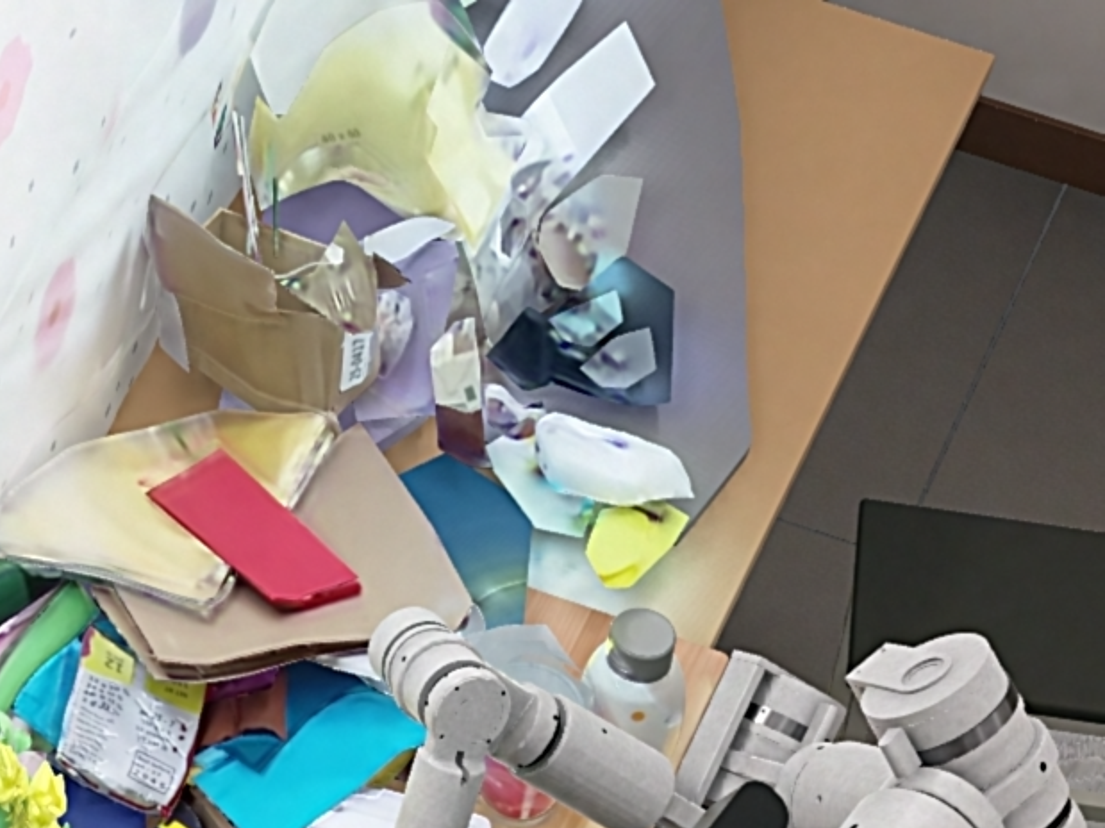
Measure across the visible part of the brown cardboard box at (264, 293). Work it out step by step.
True size ≈ 23.5 cm
Opposite edges: (172, 203), (364, 390)
Size in the image = √((364 - 172)² + (390 - 203)²) = 268 px
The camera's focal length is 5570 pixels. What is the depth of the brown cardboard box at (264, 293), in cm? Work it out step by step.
Distance from the camera = focal length × true size / size in the image = 5570 × 23.5 / 268 = 488.4 cm
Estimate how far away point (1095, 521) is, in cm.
602.5
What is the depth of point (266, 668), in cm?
461.0
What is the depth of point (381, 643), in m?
4.28
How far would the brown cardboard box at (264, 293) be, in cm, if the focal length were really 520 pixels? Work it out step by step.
Distance from the camera = focal length × true size / size in the image = 520 × 23.5 / 268 = 45.6 cm
